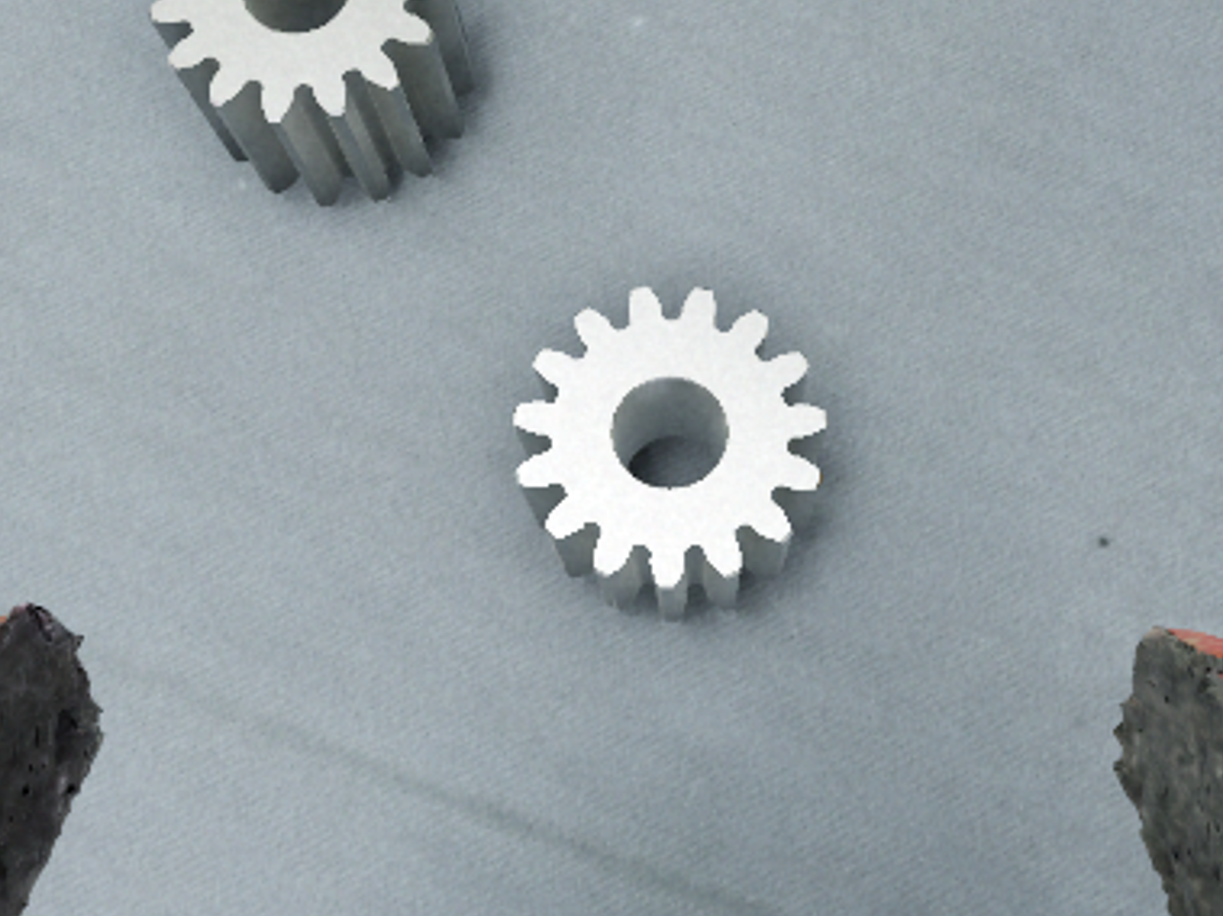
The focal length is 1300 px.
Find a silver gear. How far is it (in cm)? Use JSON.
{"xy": [611, 395], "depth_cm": 17.4}
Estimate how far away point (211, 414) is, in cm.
20.0
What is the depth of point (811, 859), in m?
0.19
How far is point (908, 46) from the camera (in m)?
0.21
